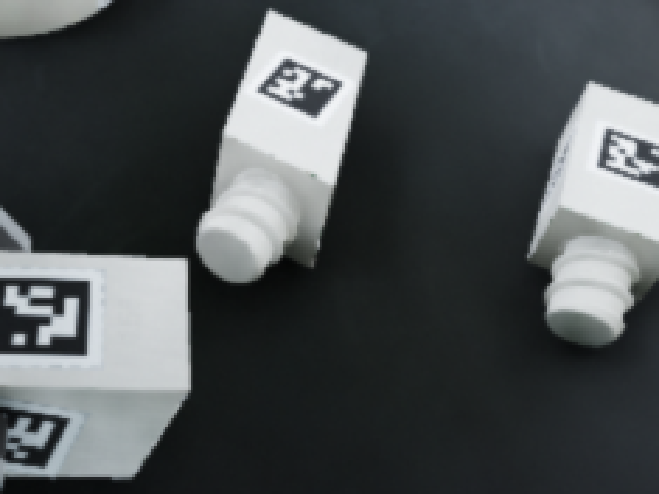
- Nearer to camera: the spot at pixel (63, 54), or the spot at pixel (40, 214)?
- The spot at pixel (40, 214).
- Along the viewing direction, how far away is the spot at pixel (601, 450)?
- ~29.6 centimetres.
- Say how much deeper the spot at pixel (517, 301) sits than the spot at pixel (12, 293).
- ~10.2 centimetres.
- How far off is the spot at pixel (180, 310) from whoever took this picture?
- ~22.9 centimetres.
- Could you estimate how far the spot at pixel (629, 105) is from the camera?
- ~34.4 centimetres.
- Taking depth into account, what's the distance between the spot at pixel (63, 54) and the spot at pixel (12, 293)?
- ~15.8 centimetres.
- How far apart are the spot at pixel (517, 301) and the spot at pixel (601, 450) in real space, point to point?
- ~5.0 centimetres.
